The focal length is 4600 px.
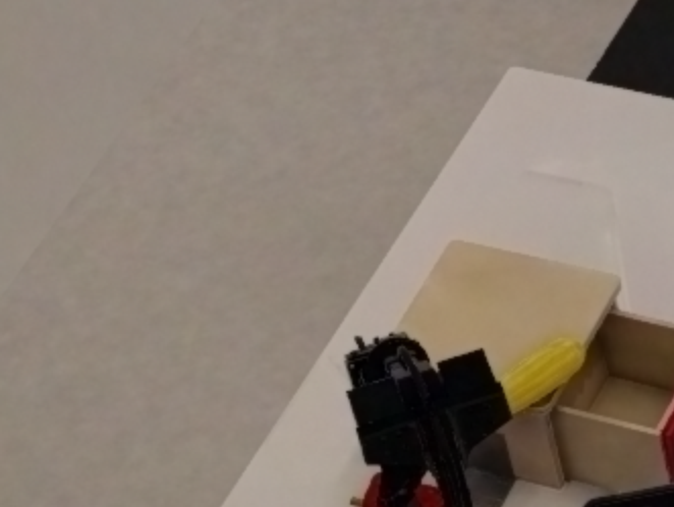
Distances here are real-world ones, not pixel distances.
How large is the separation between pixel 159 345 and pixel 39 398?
0.14 m

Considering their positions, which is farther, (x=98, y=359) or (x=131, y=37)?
(x=131, y=37)

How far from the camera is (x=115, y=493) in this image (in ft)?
15.67

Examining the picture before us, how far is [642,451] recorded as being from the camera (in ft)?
11.91

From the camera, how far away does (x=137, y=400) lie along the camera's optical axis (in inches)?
191.41

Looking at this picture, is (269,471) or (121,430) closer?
(269,471)

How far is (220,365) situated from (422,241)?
0.97 metres

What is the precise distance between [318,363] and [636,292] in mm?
272

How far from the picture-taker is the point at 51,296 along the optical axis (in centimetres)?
499.2

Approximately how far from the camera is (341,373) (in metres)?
3.84

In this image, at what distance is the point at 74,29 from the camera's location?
528.0 cm

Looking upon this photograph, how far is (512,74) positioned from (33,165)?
1201mm

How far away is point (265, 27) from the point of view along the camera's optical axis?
5.22 meters

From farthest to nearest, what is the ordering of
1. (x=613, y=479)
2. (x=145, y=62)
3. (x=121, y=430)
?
(x=145, y=62) > (x=121, y=430) > (x=613, y=479)

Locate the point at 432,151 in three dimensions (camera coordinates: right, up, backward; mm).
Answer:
(105, 111, -5030)

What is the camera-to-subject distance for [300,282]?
4933 mm

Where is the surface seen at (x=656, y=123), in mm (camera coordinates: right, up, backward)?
(276, 112, -3968)

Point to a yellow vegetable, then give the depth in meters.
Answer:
(536, 375), 3.612 meters
